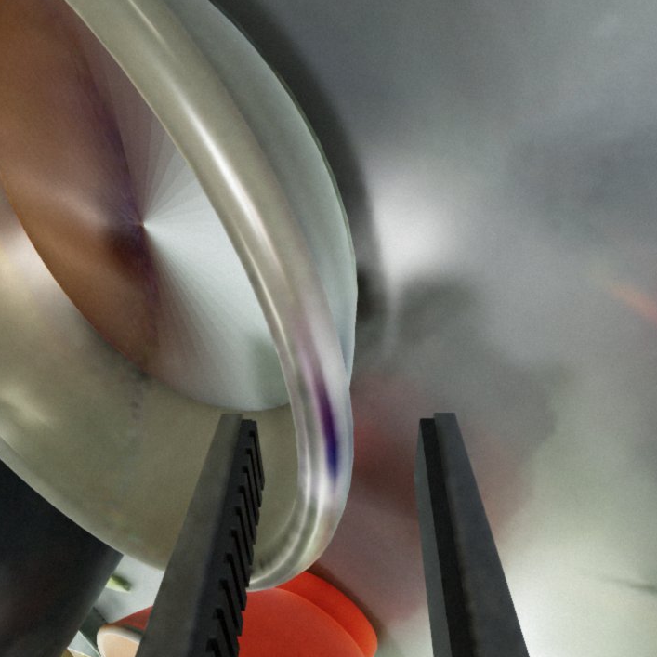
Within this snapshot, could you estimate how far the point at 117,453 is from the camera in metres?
0.25

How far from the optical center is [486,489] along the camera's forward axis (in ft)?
0.73

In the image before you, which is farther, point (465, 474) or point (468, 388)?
point (468, 388)

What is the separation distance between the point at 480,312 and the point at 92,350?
7.20 inches

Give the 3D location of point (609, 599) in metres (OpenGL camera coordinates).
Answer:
(0.111, -0.106, -0.220)

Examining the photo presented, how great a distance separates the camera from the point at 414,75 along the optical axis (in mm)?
144

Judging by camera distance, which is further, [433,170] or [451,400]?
[451,400]

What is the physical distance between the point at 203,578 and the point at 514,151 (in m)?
0.12

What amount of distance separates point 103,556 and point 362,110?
1.434ft

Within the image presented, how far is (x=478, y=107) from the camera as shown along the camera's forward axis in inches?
5.52

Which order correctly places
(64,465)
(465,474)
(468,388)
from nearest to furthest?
(465,474)
(468,388)
(64,465)

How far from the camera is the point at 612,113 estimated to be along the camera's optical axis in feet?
0.41

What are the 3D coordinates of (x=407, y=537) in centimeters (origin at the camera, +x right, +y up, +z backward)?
(3.9, -10.0, -27.3)

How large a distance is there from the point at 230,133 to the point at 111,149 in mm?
123

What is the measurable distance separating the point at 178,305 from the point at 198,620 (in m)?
0.14

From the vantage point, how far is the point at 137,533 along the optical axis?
219mm

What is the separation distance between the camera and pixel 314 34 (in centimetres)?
15.3

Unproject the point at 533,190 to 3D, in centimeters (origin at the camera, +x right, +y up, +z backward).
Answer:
(5.7, 3.8, -14.5)

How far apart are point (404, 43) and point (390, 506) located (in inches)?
8.07

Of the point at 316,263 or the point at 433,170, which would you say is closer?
the point at 316,263

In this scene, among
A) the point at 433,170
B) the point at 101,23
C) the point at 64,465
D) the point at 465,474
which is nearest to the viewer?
the point at 101,23

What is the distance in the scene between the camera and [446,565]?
90mm

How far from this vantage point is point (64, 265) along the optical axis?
9.71 inches
